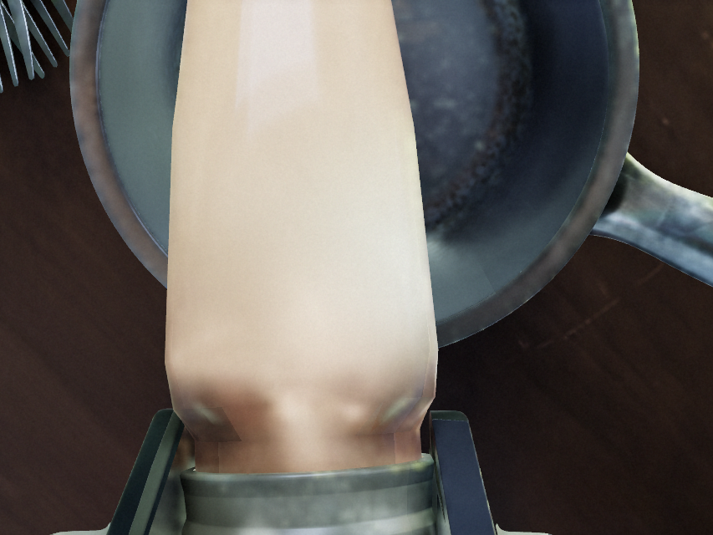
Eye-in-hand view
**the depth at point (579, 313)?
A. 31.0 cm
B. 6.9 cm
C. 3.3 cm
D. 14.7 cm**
A

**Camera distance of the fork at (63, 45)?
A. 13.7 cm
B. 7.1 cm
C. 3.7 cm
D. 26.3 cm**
D

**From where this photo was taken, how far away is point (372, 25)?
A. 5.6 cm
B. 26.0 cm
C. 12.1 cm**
C

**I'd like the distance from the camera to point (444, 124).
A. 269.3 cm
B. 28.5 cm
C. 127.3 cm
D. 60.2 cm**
B

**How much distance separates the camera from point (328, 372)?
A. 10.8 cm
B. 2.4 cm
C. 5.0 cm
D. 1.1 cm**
A

